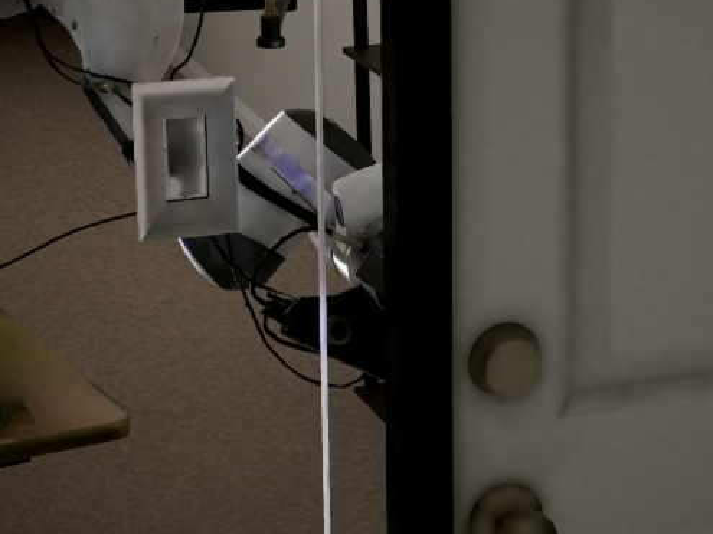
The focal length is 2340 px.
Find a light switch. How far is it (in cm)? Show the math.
Pixel: (175, 207)
Edges: (182, 79), (189, 237)
Apparent span = sqrt((189 - 182)**2 + (237 - 79)**2) = 158 px
Physical span ~ 12.4 cm
Depth = focal length * physical span / apparent span = 2340 * 12.4 / 158 = 183.6 cm
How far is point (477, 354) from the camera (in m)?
1.86
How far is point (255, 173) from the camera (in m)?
2.10
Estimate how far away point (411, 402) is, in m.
1.84
